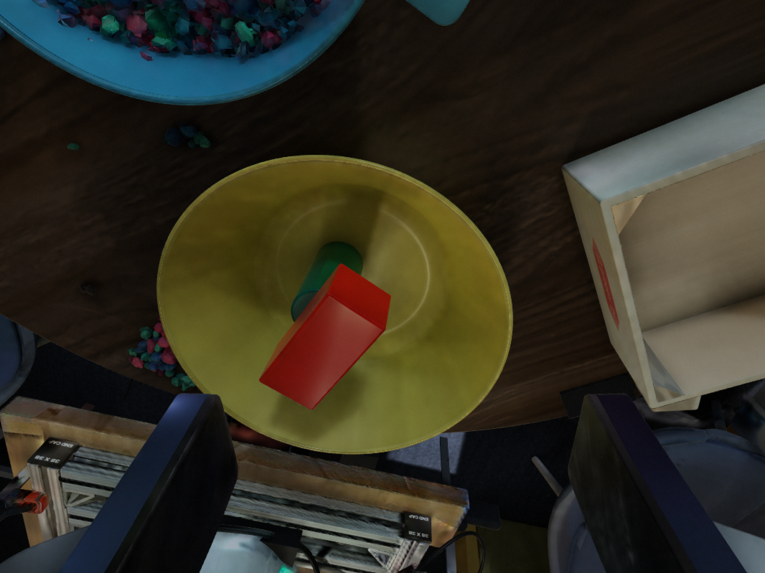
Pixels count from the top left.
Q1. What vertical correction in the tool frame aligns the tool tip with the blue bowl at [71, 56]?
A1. 2.6 inches up

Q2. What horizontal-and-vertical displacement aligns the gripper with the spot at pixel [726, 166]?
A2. 6.7 inches right, 0.5 inches up

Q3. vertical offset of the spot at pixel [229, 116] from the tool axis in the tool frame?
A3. 1.4 inches up

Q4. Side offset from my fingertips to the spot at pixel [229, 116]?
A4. 3.8 inches left

